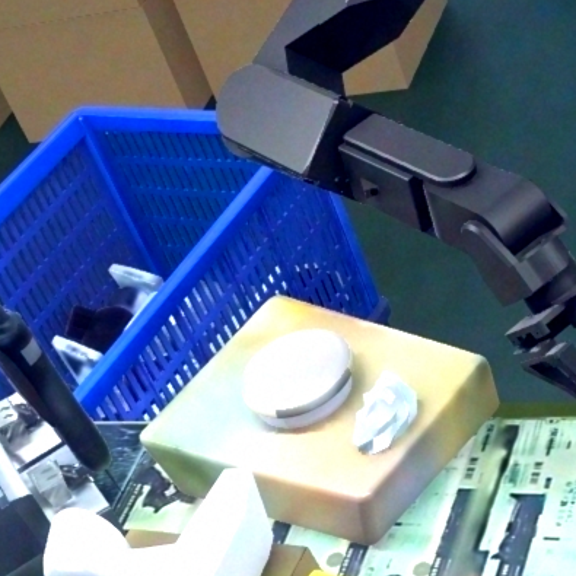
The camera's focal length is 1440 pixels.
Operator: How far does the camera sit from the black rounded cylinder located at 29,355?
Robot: 140 centimeters
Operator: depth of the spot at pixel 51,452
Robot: 154 centimeters
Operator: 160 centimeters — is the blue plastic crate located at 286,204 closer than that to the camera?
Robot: no
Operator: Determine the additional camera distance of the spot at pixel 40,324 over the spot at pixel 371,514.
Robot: 105 centimeters
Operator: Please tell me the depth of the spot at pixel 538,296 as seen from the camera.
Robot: 123 centimeters
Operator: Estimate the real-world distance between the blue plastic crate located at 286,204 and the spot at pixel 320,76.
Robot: 68 centimeters
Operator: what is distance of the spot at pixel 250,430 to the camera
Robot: 145 centimeters
